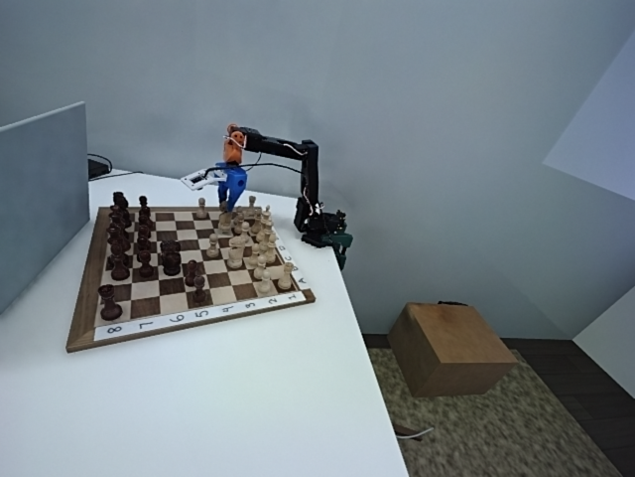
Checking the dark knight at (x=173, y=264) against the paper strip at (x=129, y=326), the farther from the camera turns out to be the dark knight.
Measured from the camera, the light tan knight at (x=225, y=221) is sixty-two centimetres away.
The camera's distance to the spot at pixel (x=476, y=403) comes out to one hundred twenty-eight centimetres.
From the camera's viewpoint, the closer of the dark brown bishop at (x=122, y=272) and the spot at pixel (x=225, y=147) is the dark brown bishop at (x=122, y=272).
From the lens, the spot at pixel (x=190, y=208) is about seventy centimetres away.
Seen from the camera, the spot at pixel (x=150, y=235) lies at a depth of fifty-seven centimetres.
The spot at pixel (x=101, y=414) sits thirty-two centimetres from the camera.
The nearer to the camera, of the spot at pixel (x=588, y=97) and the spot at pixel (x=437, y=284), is the spot at pixel (x=588, y=97).
